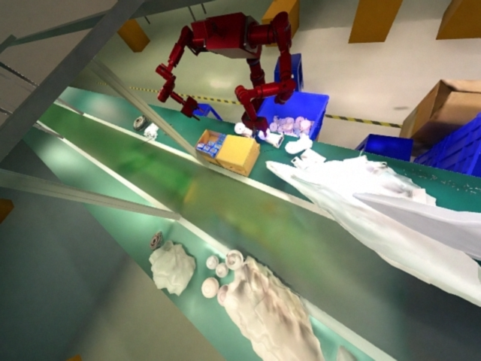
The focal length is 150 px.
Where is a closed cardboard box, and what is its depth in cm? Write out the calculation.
Position in the image: (233, 151)
Edge pixels: (222, 145), (253, 157)
Size in pixels = √((253 − 222)² + (157 − 145)²) = 33 px
Real size ≈ 22.6 cm
Depth = focal length × real size / size in pixels = 150 × 22.6 / 33 = 102.7 cm
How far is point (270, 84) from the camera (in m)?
0.81
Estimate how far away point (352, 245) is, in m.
0.75
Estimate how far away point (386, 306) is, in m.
0.64
